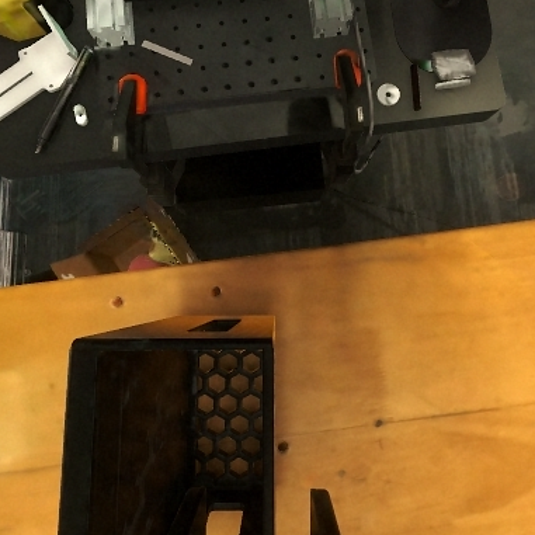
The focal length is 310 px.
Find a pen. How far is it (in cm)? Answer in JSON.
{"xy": [45, 138], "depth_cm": 33.2}
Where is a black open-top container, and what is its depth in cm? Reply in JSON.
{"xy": [135, 416], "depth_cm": 15.1}
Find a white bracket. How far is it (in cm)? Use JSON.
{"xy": [42, 62], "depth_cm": 34.6}
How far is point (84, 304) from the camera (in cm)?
25.4
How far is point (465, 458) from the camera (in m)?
0.243
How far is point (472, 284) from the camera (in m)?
0.257
